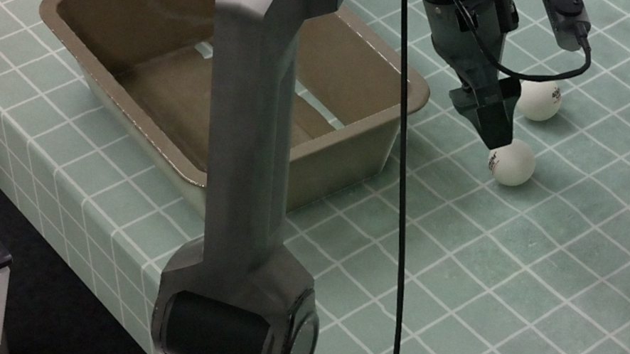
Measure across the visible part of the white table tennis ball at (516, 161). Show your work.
Physical size ≈ 4.0 cm
Edges: (491, 174), (533, 153)
Apparent size = √((533 - 491)² + (174 - 153)²) = 47 px
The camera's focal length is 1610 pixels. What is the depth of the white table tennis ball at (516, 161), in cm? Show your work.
Distance = focal length × physical size / apparent size = 1610 × 4.0 / 47 = 137.0 cm
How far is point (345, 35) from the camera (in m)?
1.40
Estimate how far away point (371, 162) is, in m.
1.36
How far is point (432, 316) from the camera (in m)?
1.26
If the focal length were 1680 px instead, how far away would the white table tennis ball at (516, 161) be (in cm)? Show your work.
Distance = focal length × physical size / apparent size = 1680 × 4.0 / 47 = 143.0 cm
